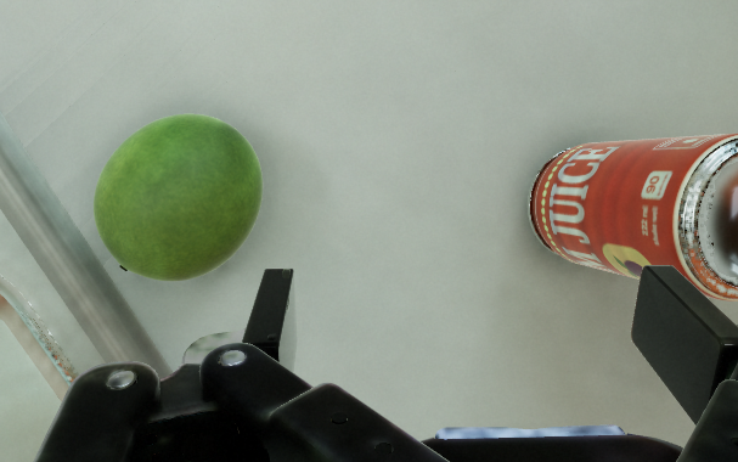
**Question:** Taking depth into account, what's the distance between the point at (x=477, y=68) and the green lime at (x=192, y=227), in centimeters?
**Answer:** Looks like 15.2 cm.

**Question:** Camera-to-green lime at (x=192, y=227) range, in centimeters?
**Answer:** The depth is 21.5 cm.

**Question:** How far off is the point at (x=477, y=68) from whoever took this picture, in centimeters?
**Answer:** The camera is 29.5 cm from the point at (x=477, y=68).

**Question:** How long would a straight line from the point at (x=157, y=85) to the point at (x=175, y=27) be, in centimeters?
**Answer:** approx 2.4 cm

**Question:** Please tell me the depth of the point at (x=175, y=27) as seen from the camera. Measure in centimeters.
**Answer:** About 26.1 cm.

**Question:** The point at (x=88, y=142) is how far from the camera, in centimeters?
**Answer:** I'd say 25.7 cm.

